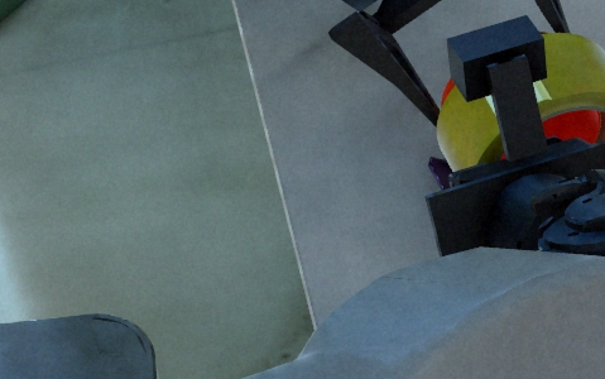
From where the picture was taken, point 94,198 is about 255 cm away.
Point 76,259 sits 250 cm from the camera.
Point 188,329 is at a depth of 244 cm.
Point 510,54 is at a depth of 132 cm.
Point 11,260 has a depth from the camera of 250 cm.
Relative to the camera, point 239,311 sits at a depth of 245 cm.
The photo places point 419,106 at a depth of 147 cm.
